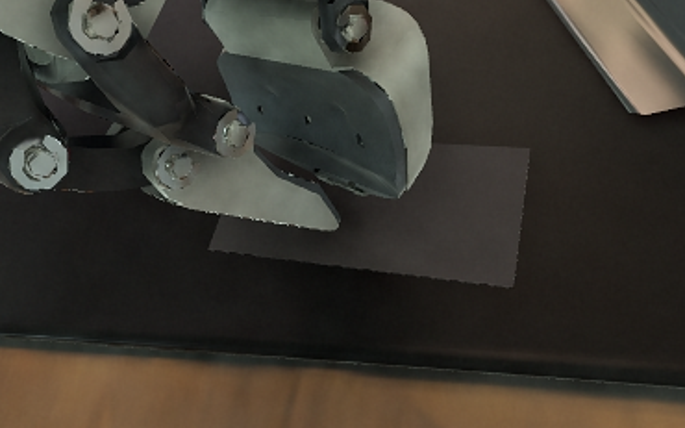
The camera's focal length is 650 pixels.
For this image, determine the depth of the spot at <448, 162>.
Roughly 16.7 cm from the viewpoint.
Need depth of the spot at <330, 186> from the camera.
That's 17.2 cm.
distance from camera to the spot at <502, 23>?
Its depth is about 19.1 cm.
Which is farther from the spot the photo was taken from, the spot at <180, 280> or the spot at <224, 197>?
The spot at <180, 280>, I'd say.
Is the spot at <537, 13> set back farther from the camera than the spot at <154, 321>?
Yes
